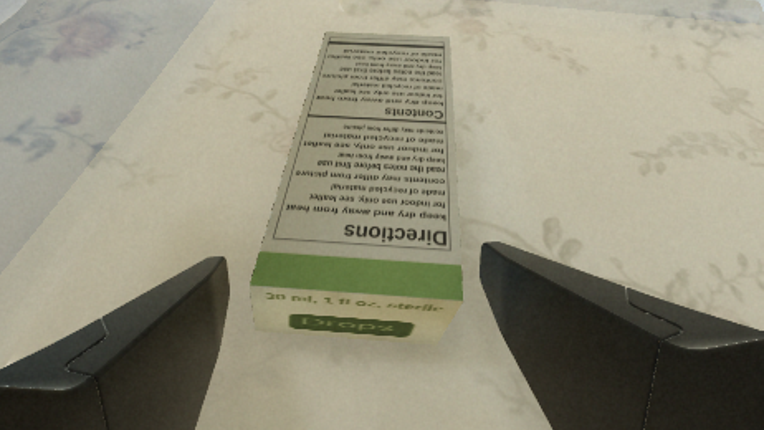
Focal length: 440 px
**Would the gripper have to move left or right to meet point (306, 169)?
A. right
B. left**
B. left

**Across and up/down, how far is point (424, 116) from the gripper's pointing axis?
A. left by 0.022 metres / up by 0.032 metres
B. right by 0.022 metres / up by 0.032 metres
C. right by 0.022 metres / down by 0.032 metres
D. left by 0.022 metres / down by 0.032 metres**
B. right by 0.022 metres / up by 0.032 metres

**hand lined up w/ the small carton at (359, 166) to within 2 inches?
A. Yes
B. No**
A. Yes

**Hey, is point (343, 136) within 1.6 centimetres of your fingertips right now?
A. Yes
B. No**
B. No

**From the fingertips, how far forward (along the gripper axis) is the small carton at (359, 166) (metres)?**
0.016 metres.

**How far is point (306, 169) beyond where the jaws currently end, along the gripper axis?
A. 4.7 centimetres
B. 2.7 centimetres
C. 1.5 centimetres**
C. 1.5 centimetres

